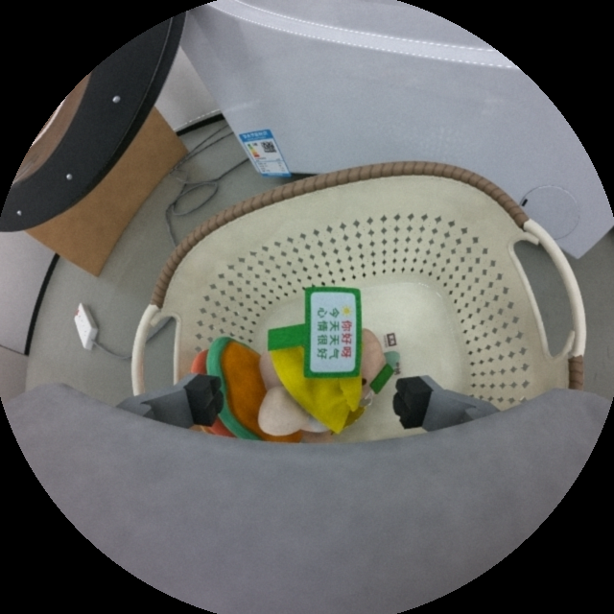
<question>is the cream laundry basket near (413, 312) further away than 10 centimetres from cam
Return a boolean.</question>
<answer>True</answer>
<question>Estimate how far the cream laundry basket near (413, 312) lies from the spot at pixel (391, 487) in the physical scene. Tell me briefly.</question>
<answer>Around 24.0 centimetres.</answer>
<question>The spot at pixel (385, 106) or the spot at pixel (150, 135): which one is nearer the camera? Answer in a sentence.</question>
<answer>The spot at pixel (385, 106) is closest.</answer>
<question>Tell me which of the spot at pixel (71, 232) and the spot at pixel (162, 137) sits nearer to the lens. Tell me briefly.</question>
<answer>The spot at pixel (71, 232), it seems.</answer>
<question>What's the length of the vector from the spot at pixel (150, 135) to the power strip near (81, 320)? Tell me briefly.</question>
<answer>Close to 68.9 centimetres.</answer>
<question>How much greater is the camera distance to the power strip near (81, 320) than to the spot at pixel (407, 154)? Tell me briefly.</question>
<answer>Looks like 22.2 centimetres.</answer>
